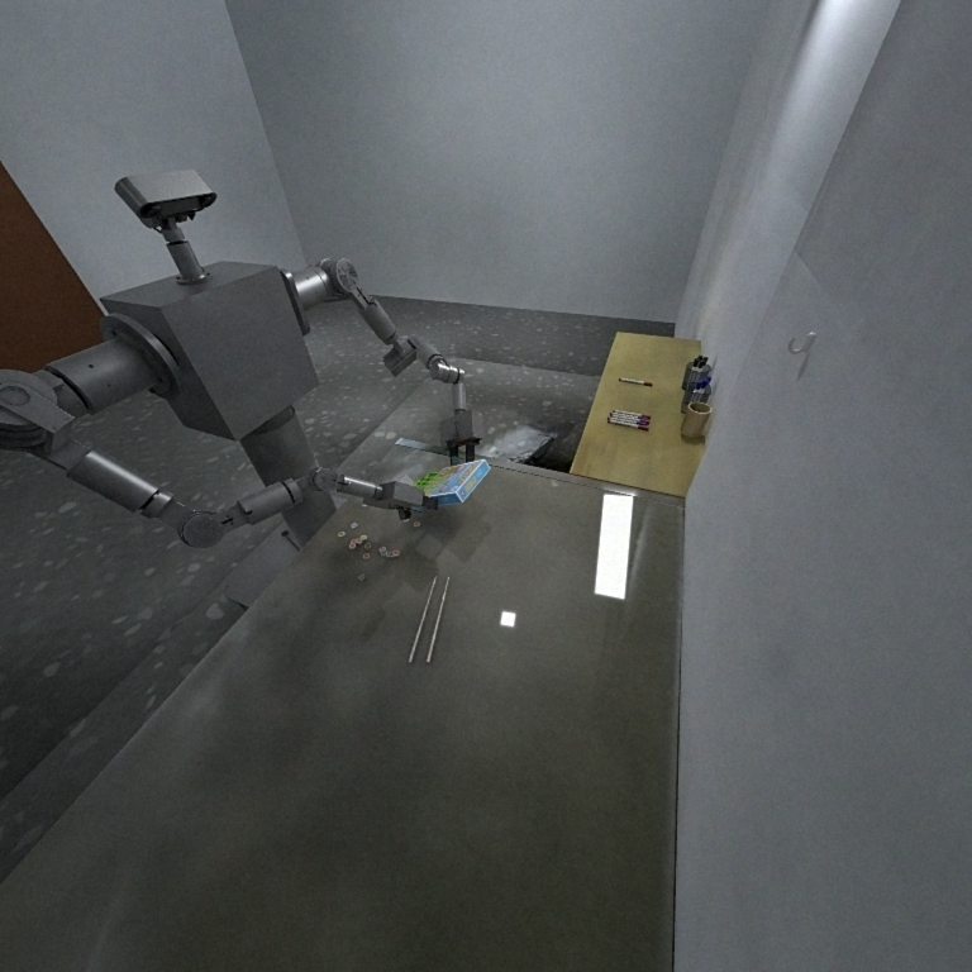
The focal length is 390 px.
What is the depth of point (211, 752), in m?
0.734
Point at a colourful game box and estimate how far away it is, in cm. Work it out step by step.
Location: (458, 481)
Edge pixels: (438, 499), (477, 460)
Span in the image = sqrt((477 - 438)^2 + (499 - 460)^2) = 55 px
Actual span: about 16.2 cm
Distance from the camera = focal length * actual span / span in the image = 390 * 16.2 / 55 = 114.9 cm
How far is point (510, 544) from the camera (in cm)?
106.9
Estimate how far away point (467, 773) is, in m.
0.695
